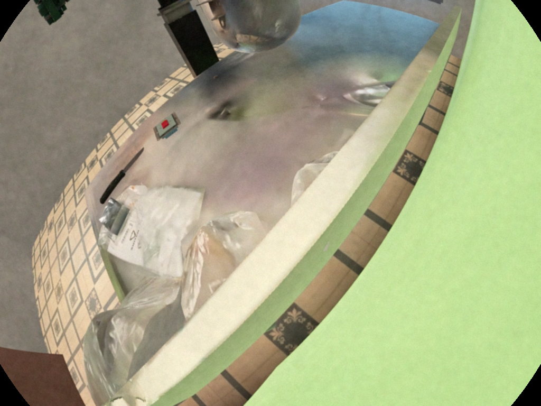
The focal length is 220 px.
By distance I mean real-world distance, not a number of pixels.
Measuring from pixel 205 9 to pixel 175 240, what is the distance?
2.180 ft

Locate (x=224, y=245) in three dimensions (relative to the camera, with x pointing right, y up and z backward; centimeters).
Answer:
(-6.6, -6.1, -30.6)

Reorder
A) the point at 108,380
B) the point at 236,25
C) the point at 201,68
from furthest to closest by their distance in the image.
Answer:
the point at 201,68 > the point at 236,25 > the point at 108,380

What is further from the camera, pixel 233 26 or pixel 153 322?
pixel 233 26

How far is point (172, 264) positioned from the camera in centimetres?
34.7

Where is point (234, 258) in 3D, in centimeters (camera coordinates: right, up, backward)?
(-5.1, -8.0, -30.0)

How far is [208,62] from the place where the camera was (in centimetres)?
86.7

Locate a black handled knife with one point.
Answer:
(103,197)

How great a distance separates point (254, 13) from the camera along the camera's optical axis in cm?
44.2

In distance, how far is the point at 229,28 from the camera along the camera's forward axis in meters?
0.496

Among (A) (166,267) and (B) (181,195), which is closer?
(A) (166,267)

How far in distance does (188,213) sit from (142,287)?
0.540ft

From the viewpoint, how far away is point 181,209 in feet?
1.298

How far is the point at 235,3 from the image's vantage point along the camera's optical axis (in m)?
0.409

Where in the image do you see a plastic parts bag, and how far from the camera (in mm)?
(152,239), 376 mm

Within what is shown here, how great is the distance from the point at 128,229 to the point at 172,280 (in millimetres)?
213

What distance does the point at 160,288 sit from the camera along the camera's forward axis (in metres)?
0.308

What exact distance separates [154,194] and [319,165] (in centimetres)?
37.5

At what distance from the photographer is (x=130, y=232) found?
42.1 centimetres
